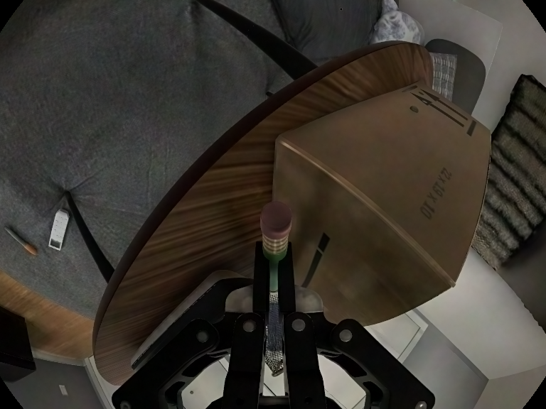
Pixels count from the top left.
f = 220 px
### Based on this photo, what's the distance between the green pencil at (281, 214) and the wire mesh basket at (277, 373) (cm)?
23.7

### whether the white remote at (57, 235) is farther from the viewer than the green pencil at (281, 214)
yes

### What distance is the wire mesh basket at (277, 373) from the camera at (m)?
0.207

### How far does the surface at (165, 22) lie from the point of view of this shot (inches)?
13.0

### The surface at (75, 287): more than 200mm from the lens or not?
yes

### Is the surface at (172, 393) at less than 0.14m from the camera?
yes

